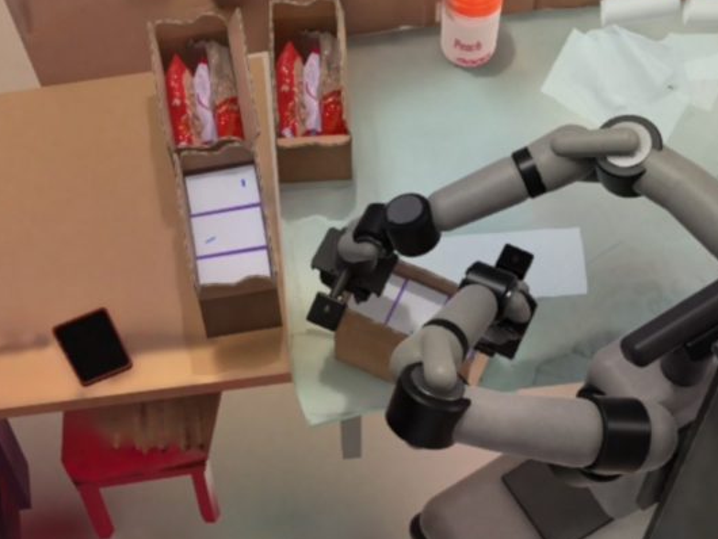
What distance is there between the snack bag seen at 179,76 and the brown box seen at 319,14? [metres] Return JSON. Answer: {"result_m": 0.23}
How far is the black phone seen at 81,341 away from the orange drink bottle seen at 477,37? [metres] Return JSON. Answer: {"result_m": 0.72}
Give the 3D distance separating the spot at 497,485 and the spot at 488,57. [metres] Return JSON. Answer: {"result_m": 0.65}
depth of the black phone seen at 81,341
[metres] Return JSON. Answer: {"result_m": 3.06}
